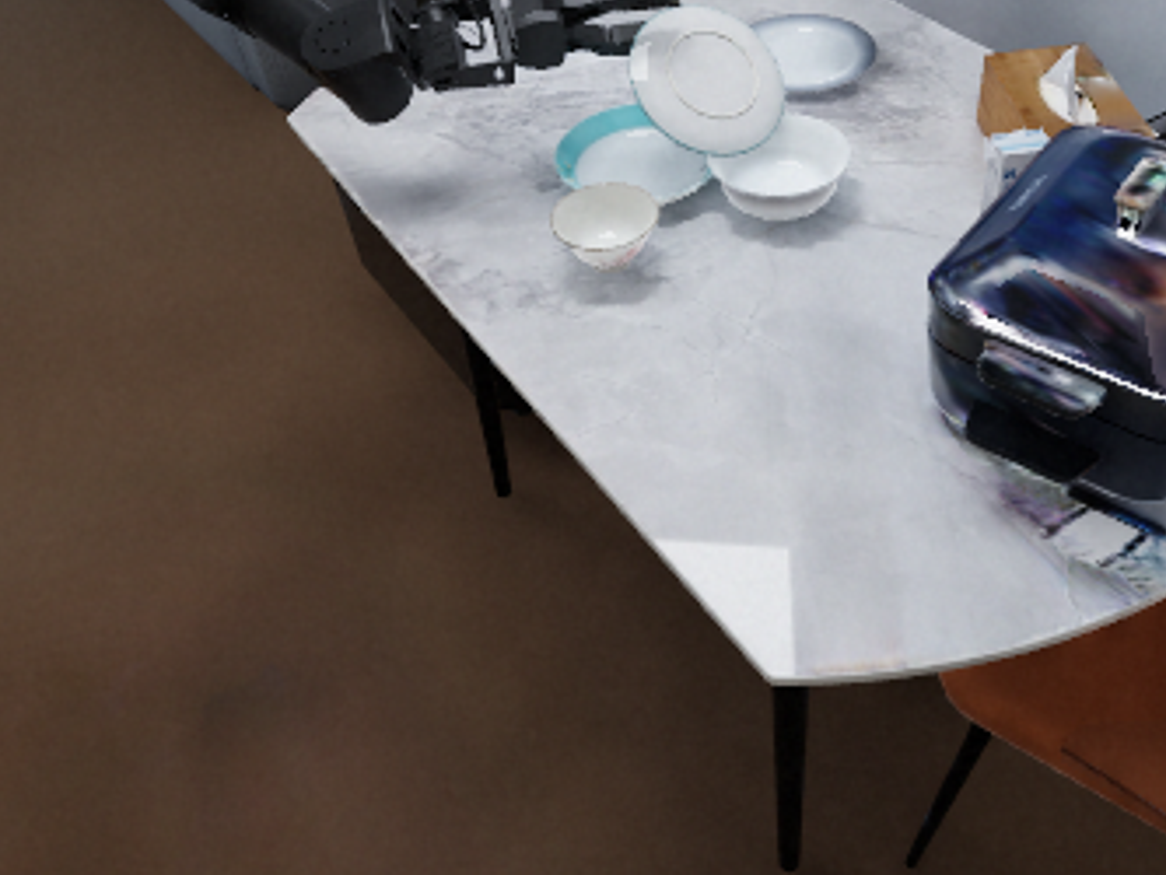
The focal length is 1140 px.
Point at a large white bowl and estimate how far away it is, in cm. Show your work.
Pixel: (789, 155)
Edges: (730, 199), (846, 138)
Size in the image = √((846 - 730)² + (199 - 138)²) = 131 px
Physical size ≈ 15.2 cm
Depth = focal length · physical size / size in the image = 1140 · 15.2 / 131 = 132.3 cm
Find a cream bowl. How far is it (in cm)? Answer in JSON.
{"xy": [583, 218], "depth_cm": 123.0}
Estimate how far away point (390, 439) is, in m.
2.085
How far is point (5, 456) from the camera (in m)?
2.122
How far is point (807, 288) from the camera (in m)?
1.176
